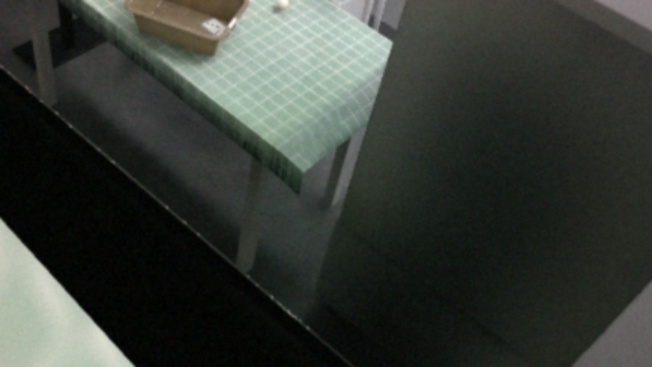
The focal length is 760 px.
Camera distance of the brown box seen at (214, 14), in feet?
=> The brown box seen at (214, 14) sits about 7.5 ft away.
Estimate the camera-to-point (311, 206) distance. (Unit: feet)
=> Point (311, 206) sits about 9.3 ft away.
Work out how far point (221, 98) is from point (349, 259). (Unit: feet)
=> About 2.0 ft, straight-line.
